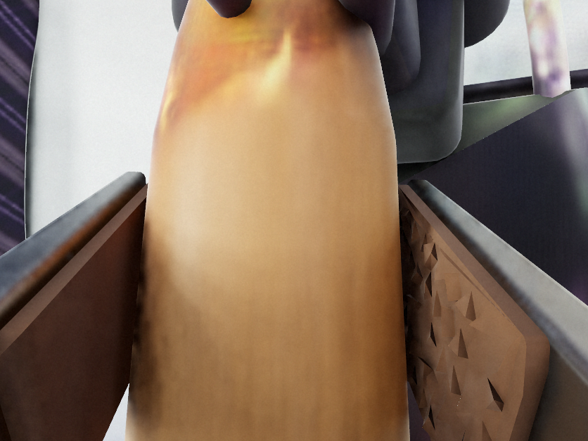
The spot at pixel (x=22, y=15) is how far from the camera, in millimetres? 327 mm.
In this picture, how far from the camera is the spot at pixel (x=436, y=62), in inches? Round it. 4 in.
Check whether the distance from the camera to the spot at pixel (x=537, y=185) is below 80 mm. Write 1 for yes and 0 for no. 0
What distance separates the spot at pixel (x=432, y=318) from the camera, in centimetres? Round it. 6 cm.
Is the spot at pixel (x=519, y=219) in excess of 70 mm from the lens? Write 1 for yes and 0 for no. 1
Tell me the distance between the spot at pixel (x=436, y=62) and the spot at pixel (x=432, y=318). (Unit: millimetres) 61 mm.
